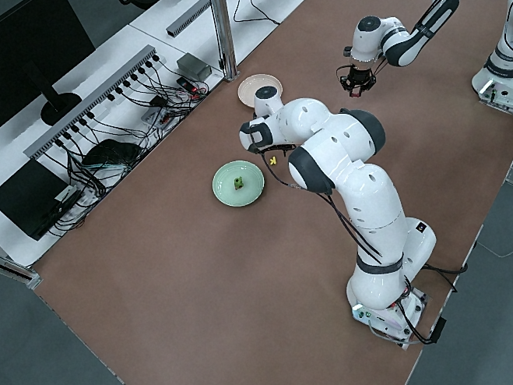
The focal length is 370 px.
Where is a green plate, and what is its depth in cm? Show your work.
Position in the image: (231, 169)
Endpoints: (212, 183), (263, 183)
Size in pixels = 263 - 212 = 51 px
Actual size ≈ 19.8 cm
Distance = focal length × actual size / size in pixels = 370 × 19.8 / 51 = 143.6 cm
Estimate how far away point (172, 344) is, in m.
1.169
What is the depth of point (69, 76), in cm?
188.8
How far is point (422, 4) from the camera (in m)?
1.908
